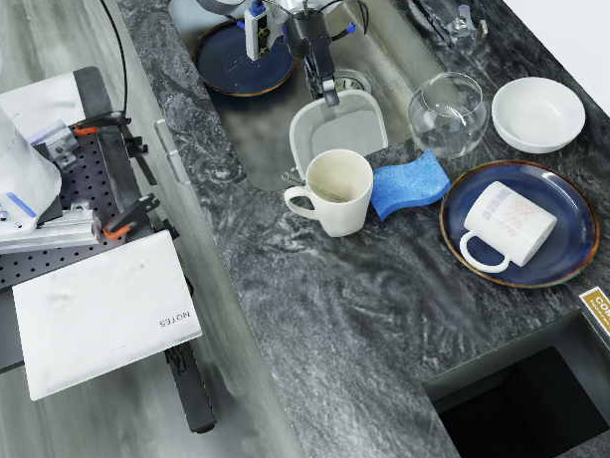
What distance separates the white bowl at pixel (562,117) from the camera? (Unit: mm) Leave out the unit. Answer: 993
Would you say the cream mug at pixel (348,173) sits under 1300 millimeters away from the camera? True or false? Answer: True.
Please report the distance between the lens and the faucet handle at pixel (479,32). (Unit: mm) Leave out the unit. Answer: 1005
What is the distance between the camera and the clear bowl at pixel (459,107)? (Unit: mm) Leave out the unit. Answer: 1020
Where along the depth axis is the spot at pixel (435,226), counting from the camera? (Unit: mm) Leave out the unit. Answer: 931
How much deeper does the spot at pixel (185,63) sit in the image than the blue sponge at pixel (390,185)? (Unit: mm) Leave out the unit. Answer: 207
